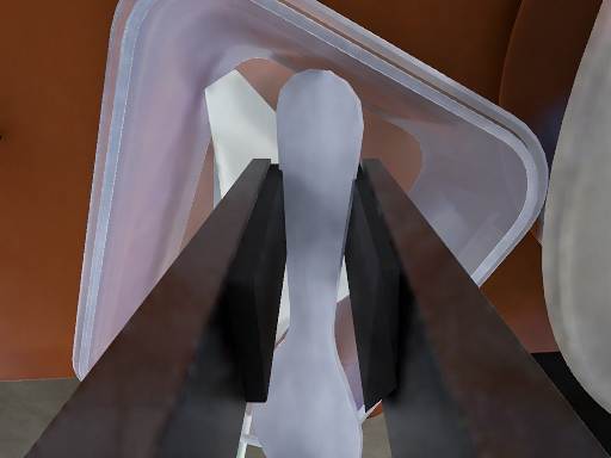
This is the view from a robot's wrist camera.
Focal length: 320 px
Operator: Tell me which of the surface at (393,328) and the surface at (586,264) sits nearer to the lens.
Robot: the surface at (393,328)
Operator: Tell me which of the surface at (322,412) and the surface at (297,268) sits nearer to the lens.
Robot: the surface at (297,268)
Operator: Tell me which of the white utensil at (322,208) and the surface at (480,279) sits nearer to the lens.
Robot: the white utensil at (322,208)
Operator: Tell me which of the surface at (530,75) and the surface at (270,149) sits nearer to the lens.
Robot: the surface at (530,75)
